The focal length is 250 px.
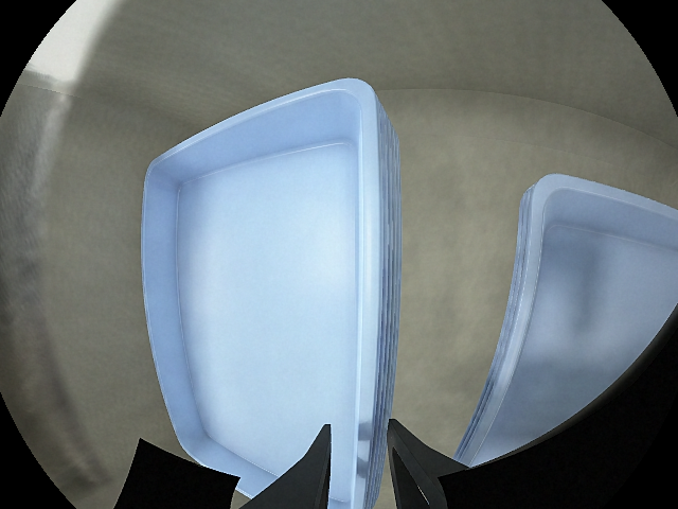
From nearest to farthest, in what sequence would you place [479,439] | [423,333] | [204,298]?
[479,439] → [423,333] → [204,298]

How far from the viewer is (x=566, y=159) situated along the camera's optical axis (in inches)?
4.22

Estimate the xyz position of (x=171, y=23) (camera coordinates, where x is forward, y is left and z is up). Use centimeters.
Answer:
(6.6, 8.3, 11.4)

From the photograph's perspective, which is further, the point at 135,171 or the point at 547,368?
the point at 135,171

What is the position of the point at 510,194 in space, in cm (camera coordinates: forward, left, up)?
(12.7, -10.5, 3.7)

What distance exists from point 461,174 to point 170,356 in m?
0.273

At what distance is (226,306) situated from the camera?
0.531 feet

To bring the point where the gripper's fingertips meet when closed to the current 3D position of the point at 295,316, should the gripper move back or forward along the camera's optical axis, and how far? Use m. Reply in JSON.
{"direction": "forward", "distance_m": 0.035}

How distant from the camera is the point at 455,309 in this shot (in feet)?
0.470

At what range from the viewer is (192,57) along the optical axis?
0.099 meters

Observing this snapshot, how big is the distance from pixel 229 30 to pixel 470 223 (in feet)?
0.568

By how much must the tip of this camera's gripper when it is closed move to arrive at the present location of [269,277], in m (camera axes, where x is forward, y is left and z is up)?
(0.041, 0.051, 0.073)

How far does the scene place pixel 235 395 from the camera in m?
0.165

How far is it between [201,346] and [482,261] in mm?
218

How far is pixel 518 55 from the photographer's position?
2.80 inches

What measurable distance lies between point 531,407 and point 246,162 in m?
0.242

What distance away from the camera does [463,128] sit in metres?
0.133

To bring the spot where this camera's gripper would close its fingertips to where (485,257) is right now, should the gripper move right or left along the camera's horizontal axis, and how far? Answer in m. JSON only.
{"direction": "right", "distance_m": 0.079}

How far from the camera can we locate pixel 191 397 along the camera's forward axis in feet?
0.622

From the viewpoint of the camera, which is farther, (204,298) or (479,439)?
(204,298)

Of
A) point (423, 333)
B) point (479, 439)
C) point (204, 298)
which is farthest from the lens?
point (204, 298)

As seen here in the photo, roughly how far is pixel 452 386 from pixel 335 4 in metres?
0.222

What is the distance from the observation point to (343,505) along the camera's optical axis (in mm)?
126

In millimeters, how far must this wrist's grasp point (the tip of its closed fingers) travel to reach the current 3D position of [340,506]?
112

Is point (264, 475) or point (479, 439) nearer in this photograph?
point (479, 439)

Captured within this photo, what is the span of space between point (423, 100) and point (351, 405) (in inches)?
7.38

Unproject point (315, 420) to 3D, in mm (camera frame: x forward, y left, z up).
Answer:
(136, 15, -105)
